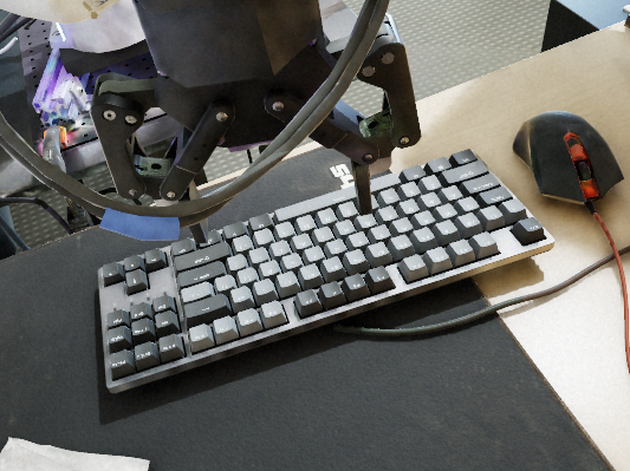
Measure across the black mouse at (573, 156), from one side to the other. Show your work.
Actual size ≈ 7.2 cm
Opposite edges: (536, 182), (603, 137)
Size in the image = √((603 - 536)² + (182 - 137)²) = 81 px
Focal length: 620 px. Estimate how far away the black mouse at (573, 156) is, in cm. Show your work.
Depth = focal length · actual size / size in the image = 620 · 7.2 / 81 = 55.1 cm
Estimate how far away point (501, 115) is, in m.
0.628
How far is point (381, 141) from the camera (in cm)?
30.3
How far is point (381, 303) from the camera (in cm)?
47.4
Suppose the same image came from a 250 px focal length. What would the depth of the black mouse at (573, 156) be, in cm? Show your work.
Depth = focal length · actual size / size in the image = 250 · 7.2 / 81 = 22.2 cm
